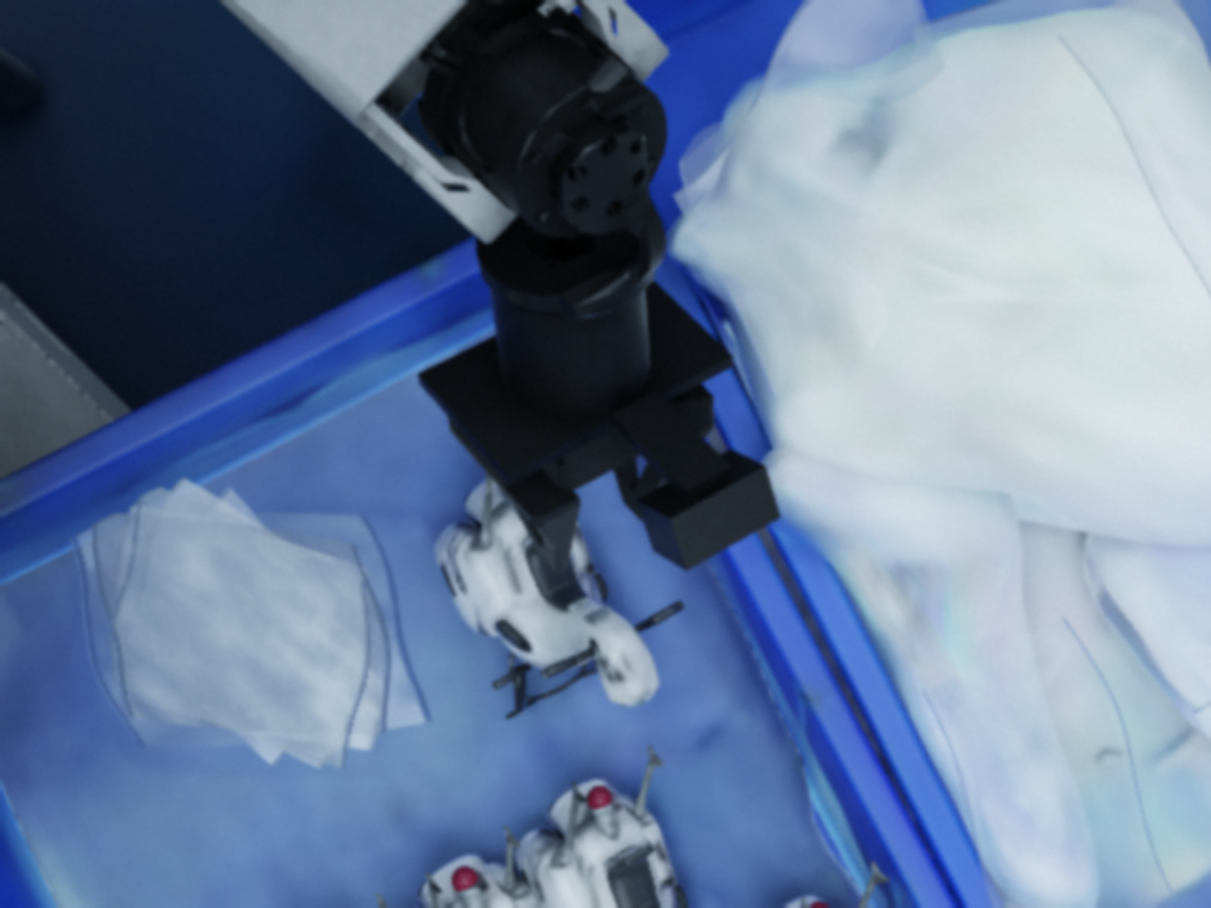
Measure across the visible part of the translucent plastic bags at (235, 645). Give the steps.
Physical span ≈ 9.0 cm
Endpoints: (206, 720), (279, 538)
Apparent span = √((279 - 206)² + (720 - 538)²) = 196 px
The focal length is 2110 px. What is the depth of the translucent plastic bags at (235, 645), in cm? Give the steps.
Depth = focal length × physical span / apparent span = 2110 × 9.0 / 196 = 96.9 cm
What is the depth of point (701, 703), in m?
1.011
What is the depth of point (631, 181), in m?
0.712
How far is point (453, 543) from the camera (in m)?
0.958
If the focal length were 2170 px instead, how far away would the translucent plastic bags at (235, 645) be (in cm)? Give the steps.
Depth = focal length × physical span / apparent span = 2170 × 9.0 / 196 = 99.6 cm
